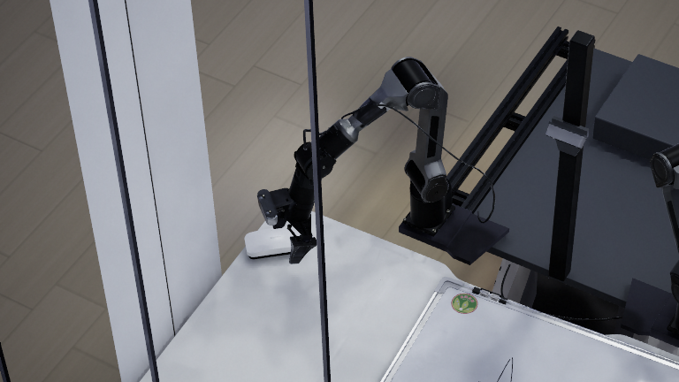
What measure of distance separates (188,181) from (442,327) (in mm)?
597

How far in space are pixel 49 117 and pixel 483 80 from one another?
1.268 meters

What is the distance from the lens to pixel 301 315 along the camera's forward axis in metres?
3.688

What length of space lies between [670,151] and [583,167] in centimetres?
61.9

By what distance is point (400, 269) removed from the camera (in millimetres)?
3766

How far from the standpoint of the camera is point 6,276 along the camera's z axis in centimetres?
479.9

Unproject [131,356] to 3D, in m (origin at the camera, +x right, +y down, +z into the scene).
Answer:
(-0.412, 0.328, 3.550)

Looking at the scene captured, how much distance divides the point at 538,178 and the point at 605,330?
0.366 metres

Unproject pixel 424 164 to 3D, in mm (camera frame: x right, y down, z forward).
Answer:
(176, -54, 3703)

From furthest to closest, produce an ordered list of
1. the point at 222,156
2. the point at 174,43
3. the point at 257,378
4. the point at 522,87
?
the point at 222,156
the point at 522,87
the point at 257,378
the point at 174,43

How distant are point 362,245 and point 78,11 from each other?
3.584ft

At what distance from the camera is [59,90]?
208.22 inches

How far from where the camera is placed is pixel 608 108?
4022mm

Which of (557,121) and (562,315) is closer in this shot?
(557,121)

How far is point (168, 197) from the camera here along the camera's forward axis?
345.1cm

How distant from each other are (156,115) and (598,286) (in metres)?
1.049

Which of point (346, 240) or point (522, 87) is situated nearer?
point (346, 240)

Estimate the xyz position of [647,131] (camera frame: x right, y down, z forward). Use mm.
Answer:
(681, -132, 3969)

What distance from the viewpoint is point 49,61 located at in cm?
537.7

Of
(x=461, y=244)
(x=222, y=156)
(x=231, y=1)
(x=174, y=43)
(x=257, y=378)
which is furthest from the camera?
(x=231, y=1)

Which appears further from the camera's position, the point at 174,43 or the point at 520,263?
the point at 520,263

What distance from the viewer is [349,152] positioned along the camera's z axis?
508.3 cm

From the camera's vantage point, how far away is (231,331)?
3664 millimetres
